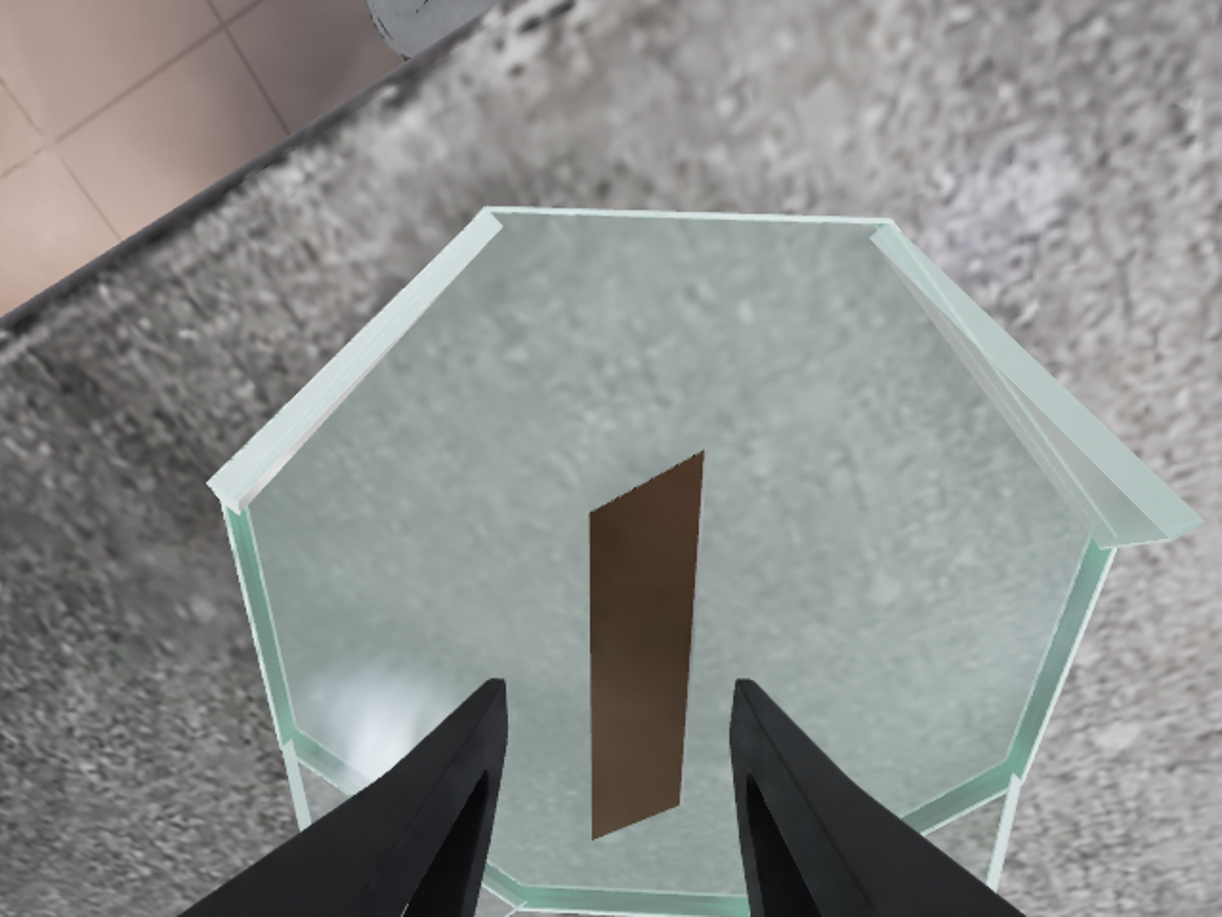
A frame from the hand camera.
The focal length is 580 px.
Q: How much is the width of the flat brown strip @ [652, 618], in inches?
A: Maybe 0.7 inches.
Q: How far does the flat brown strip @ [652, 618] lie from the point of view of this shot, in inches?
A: Maybe 3.9 inches.
